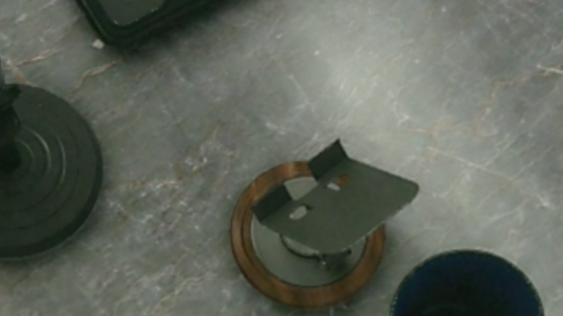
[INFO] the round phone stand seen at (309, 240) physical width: 0.09 m.
